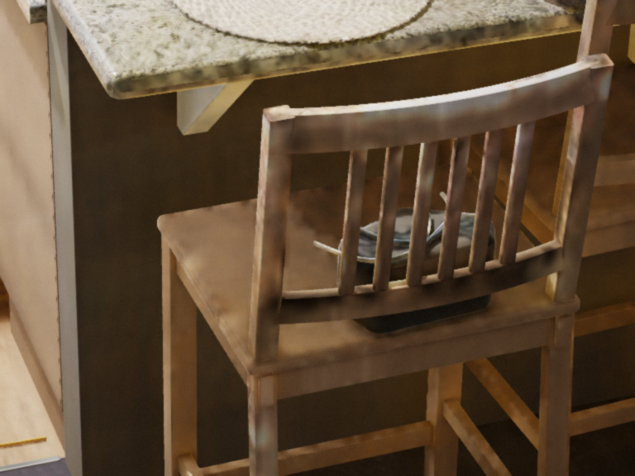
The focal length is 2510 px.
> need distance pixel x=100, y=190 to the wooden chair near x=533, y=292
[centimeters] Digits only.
75
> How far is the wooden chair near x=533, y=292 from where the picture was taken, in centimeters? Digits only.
342
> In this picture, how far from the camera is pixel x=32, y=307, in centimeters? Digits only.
424
